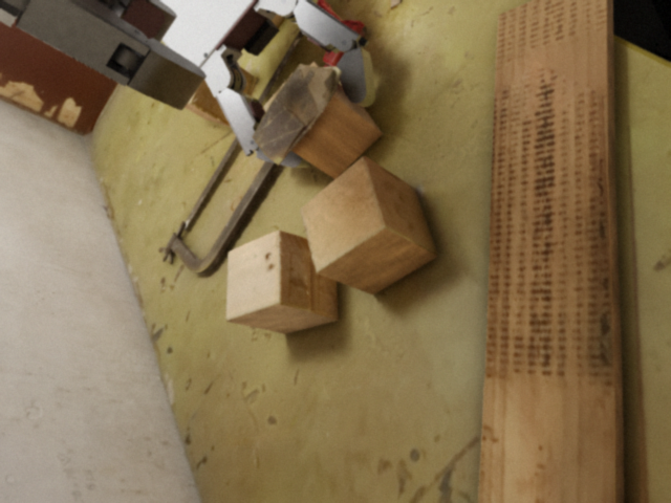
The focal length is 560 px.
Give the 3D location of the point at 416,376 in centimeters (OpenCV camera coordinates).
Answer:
(6.9, 10.6, 47.3)

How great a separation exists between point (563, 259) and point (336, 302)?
9.04 inches

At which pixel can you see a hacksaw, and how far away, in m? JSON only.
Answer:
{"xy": [265, 172], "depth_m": 0.681}

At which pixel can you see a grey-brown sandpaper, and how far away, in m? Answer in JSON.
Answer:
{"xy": [296, 110], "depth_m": 0.564}

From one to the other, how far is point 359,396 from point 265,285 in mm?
132

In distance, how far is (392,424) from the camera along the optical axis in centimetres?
47.5

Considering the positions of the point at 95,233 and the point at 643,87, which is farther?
the point at 95,233

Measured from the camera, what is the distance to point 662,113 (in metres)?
0.40

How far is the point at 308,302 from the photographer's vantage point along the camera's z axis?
52.5 cm

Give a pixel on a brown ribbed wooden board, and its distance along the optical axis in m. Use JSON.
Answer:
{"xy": [542, 330], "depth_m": 0.396}

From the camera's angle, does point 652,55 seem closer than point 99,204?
Yes

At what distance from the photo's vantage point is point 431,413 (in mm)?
453

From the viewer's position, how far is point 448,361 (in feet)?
1.50

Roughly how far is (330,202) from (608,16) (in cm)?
26.5

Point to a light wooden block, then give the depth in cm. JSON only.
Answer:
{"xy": [340, 223], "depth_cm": 47.6}

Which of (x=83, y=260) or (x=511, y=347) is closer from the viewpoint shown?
(x=511, y=347)

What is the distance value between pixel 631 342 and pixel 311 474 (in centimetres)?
30.1

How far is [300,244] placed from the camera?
542 millimetres

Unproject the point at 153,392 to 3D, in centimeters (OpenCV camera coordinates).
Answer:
(-22.7, 17.6, 69.5)

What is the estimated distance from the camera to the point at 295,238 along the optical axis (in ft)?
1.77

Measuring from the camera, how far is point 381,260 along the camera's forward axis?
0.48 metres
